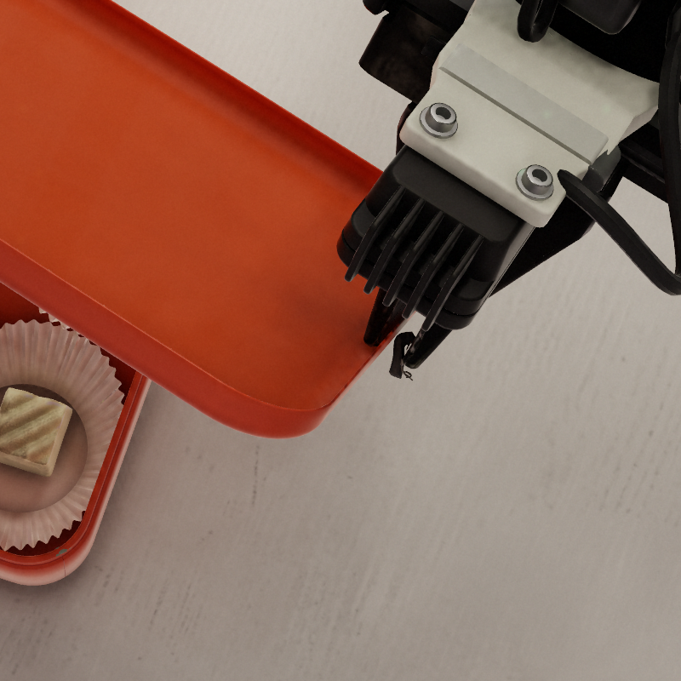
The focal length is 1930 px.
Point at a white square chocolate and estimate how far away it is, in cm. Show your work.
Position in the image: (25, 420)
Endpoints: (16, 467), (40, 396)
Size in the image = √((40 − 16)² + (467 − 396)²) = 75 px
Physical size ≈ 2.7 cm
Distance = focal length × physical size / size in the image = 1930 × 2.7 / 75 = 69.5 cm
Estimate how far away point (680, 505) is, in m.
0.72
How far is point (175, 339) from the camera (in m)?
0.49
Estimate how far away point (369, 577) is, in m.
0.70
